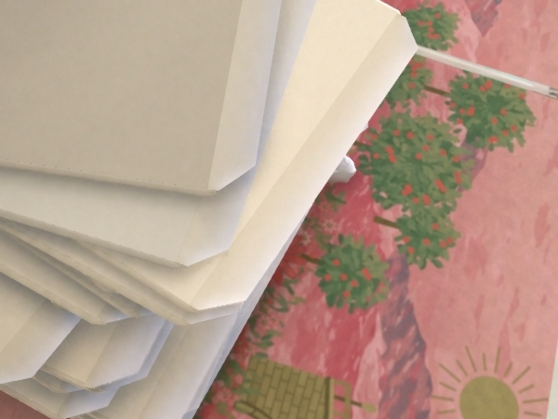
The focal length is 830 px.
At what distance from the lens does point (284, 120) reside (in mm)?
372

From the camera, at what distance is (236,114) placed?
36.5 cm

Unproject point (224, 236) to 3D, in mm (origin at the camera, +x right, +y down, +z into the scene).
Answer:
(-23, 11, 346)

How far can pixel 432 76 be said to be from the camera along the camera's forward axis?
21.05 inches

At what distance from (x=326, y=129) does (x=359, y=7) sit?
71 mm

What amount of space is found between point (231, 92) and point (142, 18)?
0.184ft

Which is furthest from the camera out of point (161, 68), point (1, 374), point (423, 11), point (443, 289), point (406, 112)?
point (423, 11)

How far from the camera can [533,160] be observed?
0.517 meters

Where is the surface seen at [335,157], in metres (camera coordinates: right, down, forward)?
(0.025, -0.023, 0.366)

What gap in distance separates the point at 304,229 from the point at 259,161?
0.124 meters

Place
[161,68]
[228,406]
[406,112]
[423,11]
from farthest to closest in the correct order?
[423,11] > [406,112] > [228,406] > [161,68]

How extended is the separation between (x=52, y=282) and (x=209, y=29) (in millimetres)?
134

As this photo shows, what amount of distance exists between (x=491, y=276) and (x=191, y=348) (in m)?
0.184

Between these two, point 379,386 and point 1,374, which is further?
point 379,386

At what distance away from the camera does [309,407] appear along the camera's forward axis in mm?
437

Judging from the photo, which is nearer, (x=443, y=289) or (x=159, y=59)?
(x=159, y=59)

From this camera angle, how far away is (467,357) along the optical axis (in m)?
0.459

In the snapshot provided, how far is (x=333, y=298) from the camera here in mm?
464

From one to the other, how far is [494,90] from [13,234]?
325mm

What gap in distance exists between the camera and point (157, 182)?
348mm

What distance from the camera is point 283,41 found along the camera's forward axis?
390mm

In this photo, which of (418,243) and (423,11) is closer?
(418,243)

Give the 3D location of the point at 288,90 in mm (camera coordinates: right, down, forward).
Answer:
(4, -54, 379)
